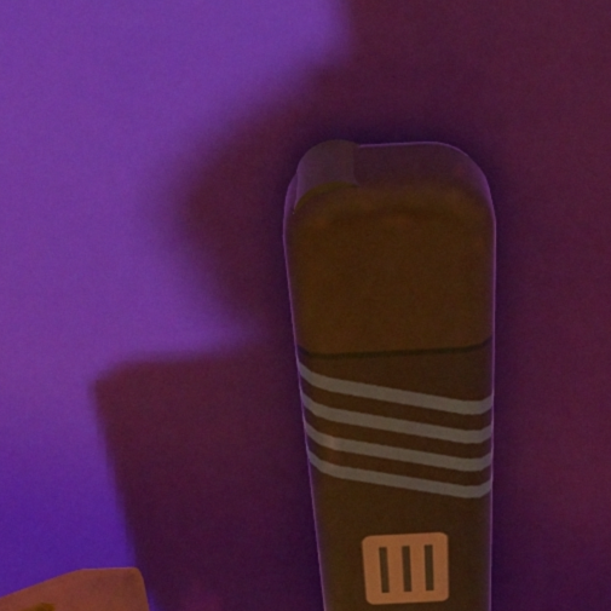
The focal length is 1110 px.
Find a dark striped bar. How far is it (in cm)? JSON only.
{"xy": [380, 269], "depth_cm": 11.0}
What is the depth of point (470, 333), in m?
0.115
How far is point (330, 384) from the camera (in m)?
0.118
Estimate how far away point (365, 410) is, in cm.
12.0
